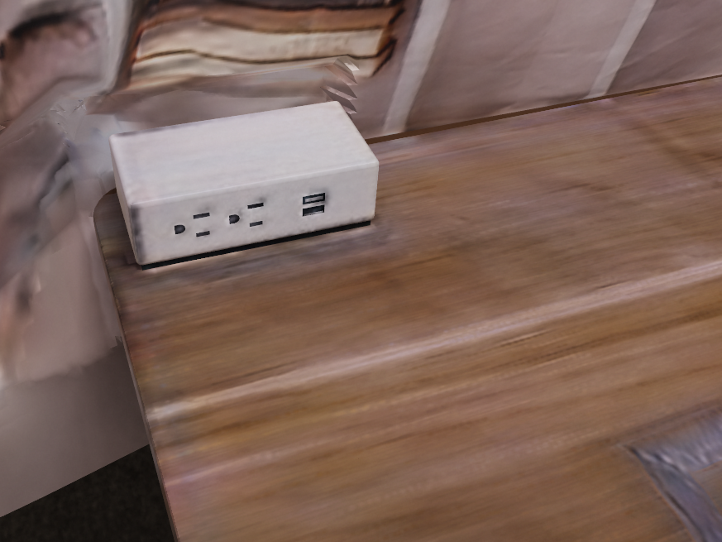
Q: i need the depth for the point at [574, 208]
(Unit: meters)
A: approximately 0.540 metres
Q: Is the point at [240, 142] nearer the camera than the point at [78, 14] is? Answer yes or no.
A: no
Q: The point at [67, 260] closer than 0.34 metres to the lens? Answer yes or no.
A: no
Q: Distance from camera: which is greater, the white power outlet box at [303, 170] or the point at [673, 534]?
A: the white power outlet box at [303, 170]
